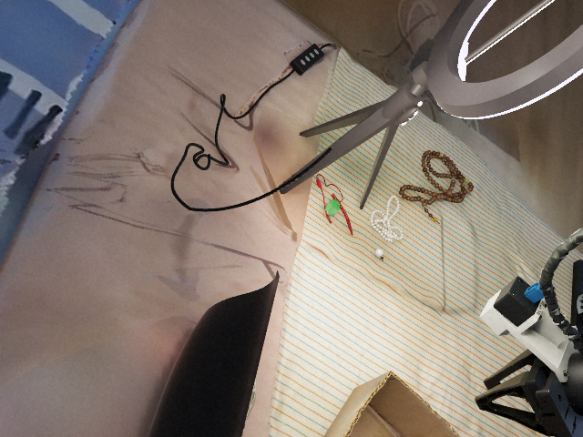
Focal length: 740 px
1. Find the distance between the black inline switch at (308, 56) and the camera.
99.1 centimeters.
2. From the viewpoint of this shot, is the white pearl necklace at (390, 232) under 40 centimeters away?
Nope.
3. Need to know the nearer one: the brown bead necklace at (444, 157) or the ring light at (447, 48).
The ring light.
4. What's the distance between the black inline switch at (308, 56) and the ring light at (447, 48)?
27.9 centimeters.
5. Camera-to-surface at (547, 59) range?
60.6 centimeters.
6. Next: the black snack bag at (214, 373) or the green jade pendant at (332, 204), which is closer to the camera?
The black snack bag.
